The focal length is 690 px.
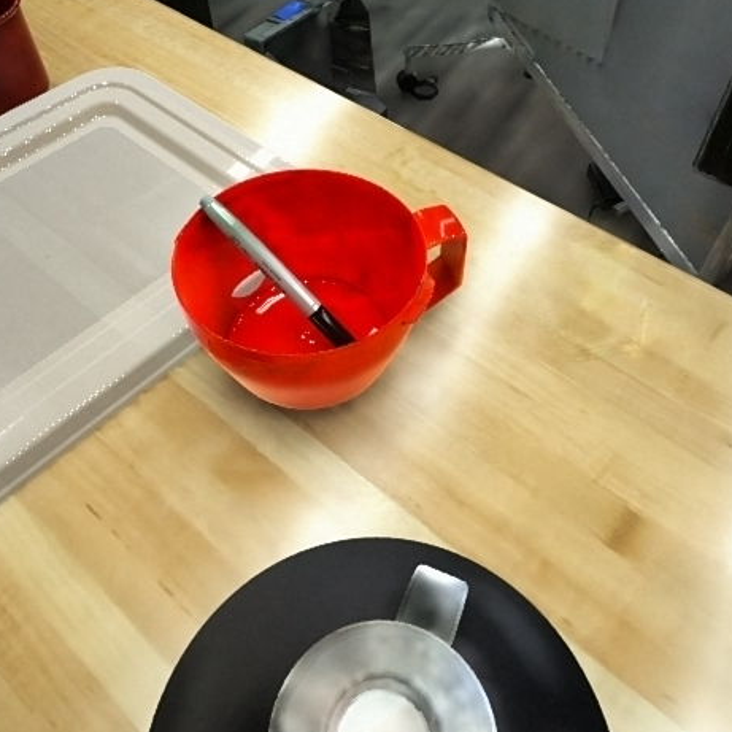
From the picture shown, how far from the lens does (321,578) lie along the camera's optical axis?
0.110m

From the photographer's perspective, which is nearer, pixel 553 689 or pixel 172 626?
pixel 553 689

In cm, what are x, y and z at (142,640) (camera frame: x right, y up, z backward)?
(-10.6, -13.0, -33.3)

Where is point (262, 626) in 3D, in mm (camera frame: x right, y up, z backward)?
(-15, -39, -104)

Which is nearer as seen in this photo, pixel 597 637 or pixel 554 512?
pixel 597 637

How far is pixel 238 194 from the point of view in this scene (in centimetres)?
39.9

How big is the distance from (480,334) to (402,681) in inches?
14.54

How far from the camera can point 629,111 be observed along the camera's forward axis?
152.6 cm

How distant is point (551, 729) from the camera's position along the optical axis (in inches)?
3.79

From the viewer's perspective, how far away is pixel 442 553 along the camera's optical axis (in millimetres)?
115

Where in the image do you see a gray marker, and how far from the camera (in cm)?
(269, 259), 38.6 cm

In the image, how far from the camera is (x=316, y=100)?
0.575m

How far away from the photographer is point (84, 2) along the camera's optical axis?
669mm

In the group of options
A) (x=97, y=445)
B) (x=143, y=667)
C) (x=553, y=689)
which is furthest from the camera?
(x=97, y=445)

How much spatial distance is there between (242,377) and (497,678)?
0.276 meters

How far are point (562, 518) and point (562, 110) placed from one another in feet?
5.470

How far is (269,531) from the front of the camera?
363mm
